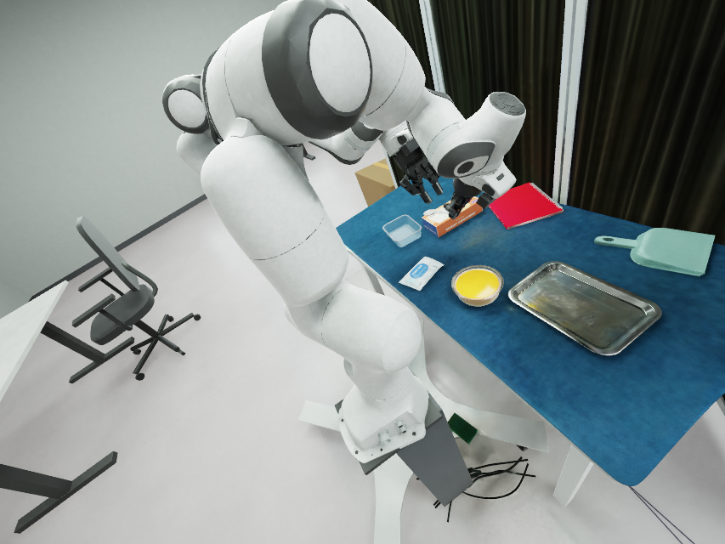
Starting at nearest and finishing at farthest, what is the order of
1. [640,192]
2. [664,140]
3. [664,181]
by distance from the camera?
[664,140], [664,181], [640,192]

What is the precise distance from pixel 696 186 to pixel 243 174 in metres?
1.140

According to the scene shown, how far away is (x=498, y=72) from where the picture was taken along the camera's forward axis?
3.341 feet

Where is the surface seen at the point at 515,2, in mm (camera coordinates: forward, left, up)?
(858, -435, 781)

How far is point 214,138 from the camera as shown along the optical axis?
324mm

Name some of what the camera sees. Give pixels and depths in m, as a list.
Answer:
- silver metal tray [597,309]: 0.691 m
- clear plastic container [404,227]: 1.177 m
- red spiral notebook [527,199]: 1.034 m
- bowl [479,280]: 0.809 m
- green dustpan [687,257]: 0.698 m

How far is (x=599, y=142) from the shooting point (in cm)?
91.1

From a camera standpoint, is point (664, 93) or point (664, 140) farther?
point (664, 140)

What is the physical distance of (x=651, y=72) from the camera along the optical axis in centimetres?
73.6

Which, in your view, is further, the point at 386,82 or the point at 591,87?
the point at 591,87

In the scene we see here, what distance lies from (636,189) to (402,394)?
96.3cm

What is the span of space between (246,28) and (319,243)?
0.658 feet

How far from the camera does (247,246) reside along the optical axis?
30.1cm

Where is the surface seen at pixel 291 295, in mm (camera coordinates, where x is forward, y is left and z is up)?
(352, 91, -30)

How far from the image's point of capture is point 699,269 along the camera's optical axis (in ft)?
2.203

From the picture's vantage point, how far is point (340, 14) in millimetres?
223

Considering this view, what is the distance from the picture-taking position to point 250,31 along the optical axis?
23.6cm

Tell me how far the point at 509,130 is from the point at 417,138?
170 millimetres
